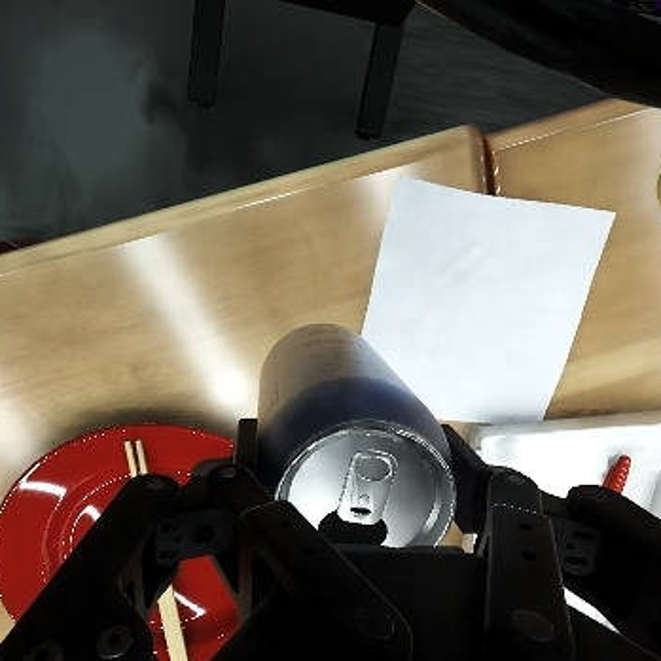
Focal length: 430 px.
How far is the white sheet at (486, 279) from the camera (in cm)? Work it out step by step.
True size: about 16.5 cm
Edges: (457, 420), (504, 197)
Size in the image = sqrt((504 - 457)^2 + (420 - 197)^2) = 228 px
Depth = focal length * true size / size in the image = 430 * 16.5 / 228 = 31.1 cm
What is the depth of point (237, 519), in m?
0.097
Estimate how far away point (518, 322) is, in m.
0.320
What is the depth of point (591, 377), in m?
0.340
